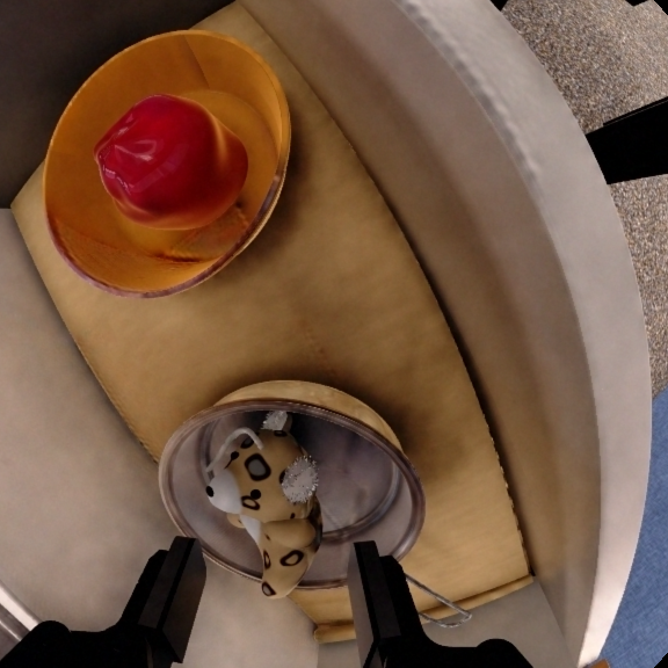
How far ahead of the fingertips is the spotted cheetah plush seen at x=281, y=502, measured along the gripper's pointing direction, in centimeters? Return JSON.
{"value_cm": 1.1}
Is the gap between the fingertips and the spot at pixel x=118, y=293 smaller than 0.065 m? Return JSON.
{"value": false}
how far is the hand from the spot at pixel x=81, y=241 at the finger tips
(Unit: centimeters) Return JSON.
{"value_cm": 12.2}
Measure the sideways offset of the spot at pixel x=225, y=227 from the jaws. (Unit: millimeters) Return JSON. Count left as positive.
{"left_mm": 17}
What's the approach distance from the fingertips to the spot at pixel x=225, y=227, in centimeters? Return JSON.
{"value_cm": 4.3}
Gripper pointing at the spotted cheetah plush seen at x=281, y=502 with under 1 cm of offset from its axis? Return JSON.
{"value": false}
